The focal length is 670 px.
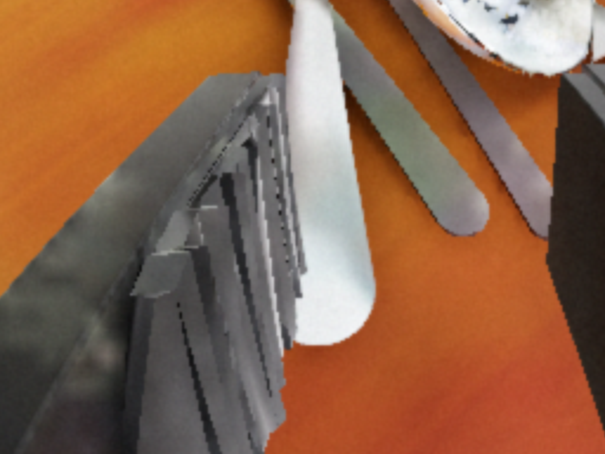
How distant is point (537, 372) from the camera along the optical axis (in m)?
0.111

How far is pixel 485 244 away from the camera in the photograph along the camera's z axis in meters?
0.125

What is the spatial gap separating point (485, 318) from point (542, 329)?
11mm

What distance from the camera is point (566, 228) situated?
74 millimetres

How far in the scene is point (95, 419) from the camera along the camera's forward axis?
3.5cm

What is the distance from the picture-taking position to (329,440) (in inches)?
4.34

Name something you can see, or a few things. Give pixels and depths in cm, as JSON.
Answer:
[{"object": "long steel spoon", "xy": [433, 50], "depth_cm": 14.7}]

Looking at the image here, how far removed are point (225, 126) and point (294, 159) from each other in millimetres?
70

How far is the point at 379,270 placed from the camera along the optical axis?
0.409 ft

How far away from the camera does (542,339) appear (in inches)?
4.50

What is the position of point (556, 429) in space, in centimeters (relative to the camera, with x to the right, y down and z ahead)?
(4.3, 3.6, 10.6)

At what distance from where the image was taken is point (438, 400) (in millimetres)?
111

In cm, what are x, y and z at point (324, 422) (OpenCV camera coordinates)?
(0.3, 3.4, 11.2)
